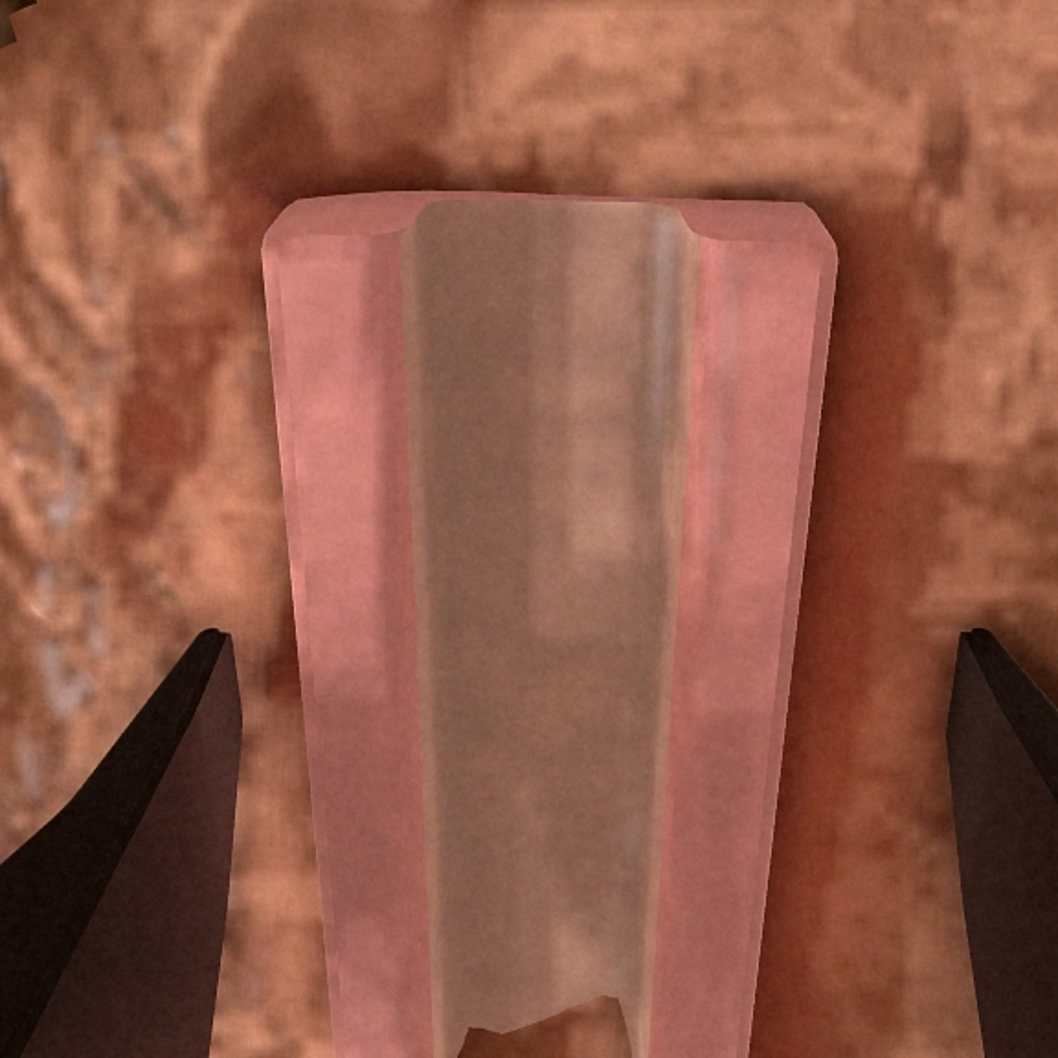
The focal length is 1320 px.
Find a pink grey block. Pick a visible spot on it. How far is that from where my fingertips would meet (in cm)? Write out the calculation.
Where the fingertips would meet: pixel (593, 676), depth: about 13.6 cm
Pink grey block: pixel (472, 428), depth: about 12.3 cm
Ahead = object depth - fingertip depth = 12.3 - 13.6 = -1.3 cm
Right of the fingertips: about -1.2 cm
Down from the fingertips: about -2.5 cm
Total distance = sqrt(ahead^2 + right^2 + down^2) = sqrt((-1.3)^2 + (-1.2)^2 + (-2.5)^2) = 3.1 cm
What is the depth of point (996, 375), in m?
0.119
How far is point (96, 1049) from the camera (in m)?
0.100
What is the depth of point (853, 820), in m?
0.144
